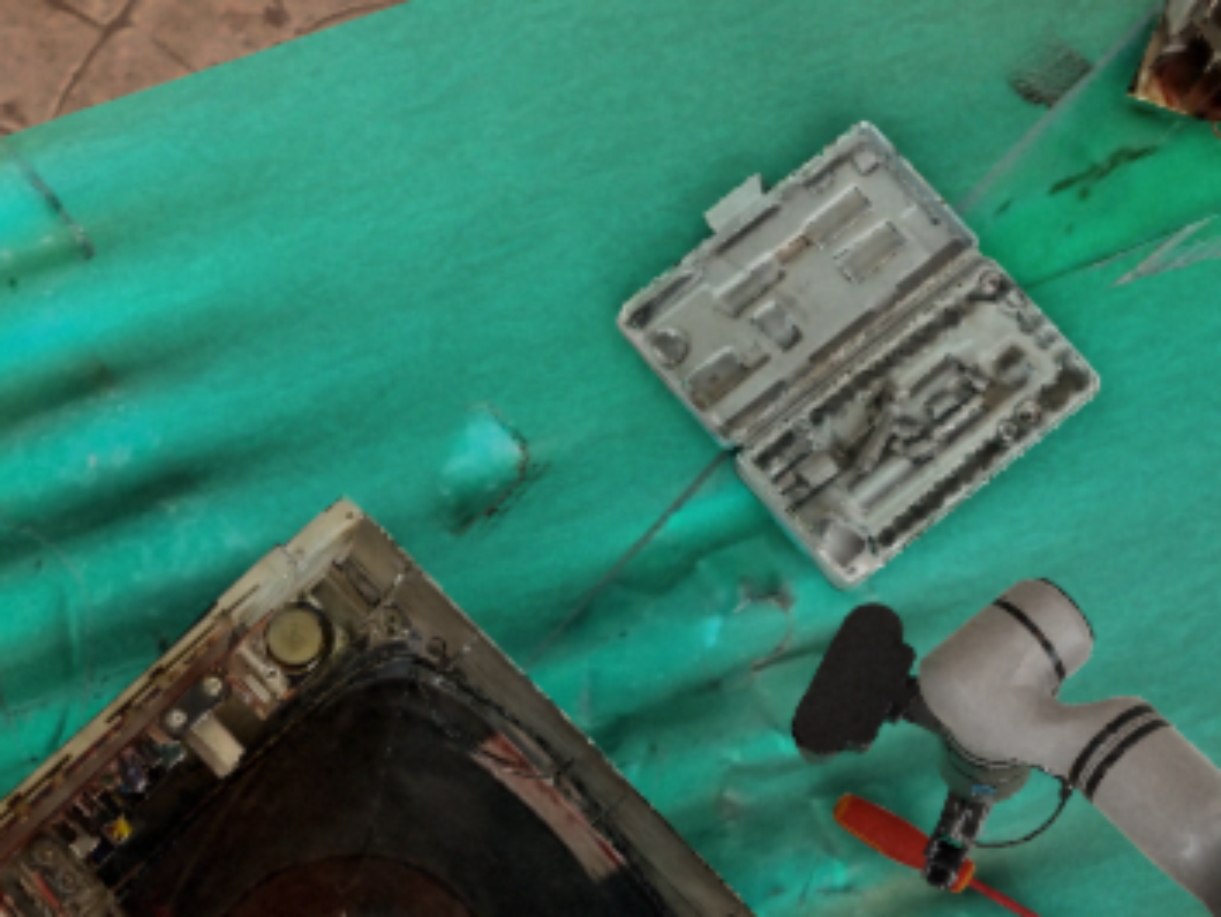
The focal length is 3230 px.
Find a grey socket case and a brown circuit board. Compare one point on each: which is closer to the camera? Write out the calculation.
Grey socket case: at (797, 285), depth ≈ 225.4 cm
Brown circuit board: at (81, 842), depth ≈ 194.8 cm
Compare the depths: 194.8 < 225.4
Answer: brown circuit board
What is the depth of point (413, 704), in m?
2.047
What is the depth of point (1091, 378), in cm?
223.6
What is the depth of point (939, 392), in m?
2.231
